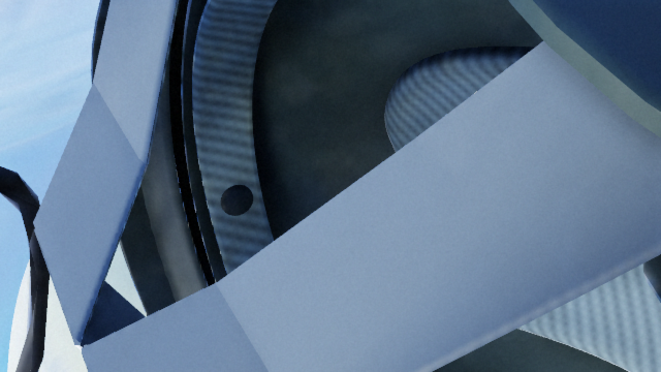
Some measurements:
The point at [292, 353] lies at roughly 6.7 cm from the camera.
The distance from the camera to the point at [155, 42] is 10.2 cm.
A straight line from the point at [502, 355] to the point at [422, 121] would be 7.5 cm long.
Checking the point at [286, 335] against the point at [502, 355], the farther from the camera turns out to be the point at [502, 355].
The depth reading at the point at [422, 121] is 23.1 cm.
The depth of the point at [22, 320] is 40.8 cm.
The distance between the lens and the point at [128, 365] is 7.9 cm.
